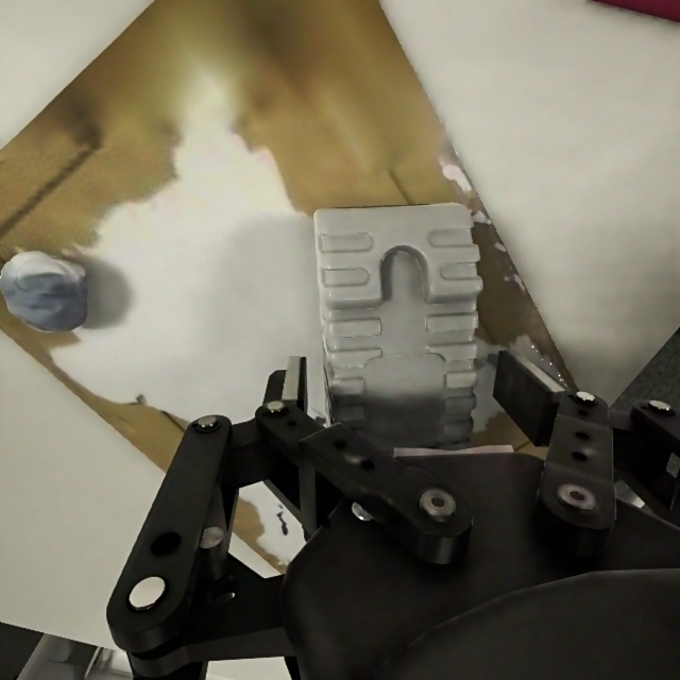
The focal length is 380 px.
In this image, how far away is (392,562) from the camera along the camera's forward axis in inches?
2.67

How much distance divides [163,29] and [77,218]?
80mm

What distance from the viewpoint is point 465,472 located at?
0.089 m

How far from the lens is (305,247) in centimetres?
17.0

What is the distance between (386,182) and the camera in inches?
6.44

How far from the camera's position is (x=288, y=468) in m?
0.115

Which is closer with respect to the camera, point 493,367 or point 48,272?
point 48,272

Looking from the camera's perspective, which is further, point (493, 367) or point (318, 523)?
point (493, 367)

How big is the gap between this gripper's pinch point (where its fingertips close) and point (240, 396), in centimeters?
8.2

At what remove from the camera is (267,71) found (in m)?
0.146

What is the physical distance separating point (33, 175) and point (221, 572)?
0.554 ft

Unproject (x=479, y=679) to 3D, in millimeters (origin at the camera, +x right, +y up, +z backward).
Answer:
(12, -30, -34)

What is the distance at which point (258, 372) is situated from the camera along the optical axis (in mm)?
190

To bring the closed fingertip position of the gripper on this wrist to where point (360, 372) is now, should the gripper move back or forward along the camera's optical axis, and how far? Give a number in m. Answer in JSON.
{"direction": "back", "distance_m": 0.035}

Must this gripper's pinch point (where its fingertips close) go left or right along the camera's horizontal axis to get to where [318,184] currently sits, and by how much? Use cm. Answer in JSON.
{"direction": "left", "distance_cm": 3.5}

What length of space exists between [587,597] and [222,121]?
0.174m

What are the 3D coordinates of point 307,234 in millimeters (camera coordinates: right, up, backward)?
(-14, 47, -169)

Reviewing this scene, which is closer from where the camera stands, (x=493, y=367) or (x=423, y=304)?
(x=423, y=304)

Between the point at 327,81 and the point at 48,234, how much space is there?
132mm

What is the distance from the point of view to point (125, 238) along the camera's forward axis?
0.164 metres

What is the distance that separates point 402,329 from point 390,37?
0.369ft

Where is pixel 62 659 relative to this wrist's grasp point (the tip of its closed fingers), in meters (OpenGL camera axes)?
(-0.285, -0.288, -0.184)

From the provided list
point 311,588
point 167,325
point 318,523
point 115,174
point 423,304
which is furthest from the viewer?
point 167,325

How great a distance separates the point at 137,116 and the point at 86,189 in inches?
1.44

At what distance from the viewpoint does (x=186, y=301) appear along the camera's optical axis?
17.5 centimetres

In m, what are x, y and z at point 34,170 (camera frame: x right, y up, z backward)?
(-0.122, 0.068, -0.152)

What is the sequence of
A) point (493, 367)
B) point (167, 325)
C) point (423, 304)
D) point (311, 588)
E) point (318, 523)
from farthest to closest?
point (493, 367) → point (167, 325) → point (423, 304) → point (318, 523) → point (311, 588)
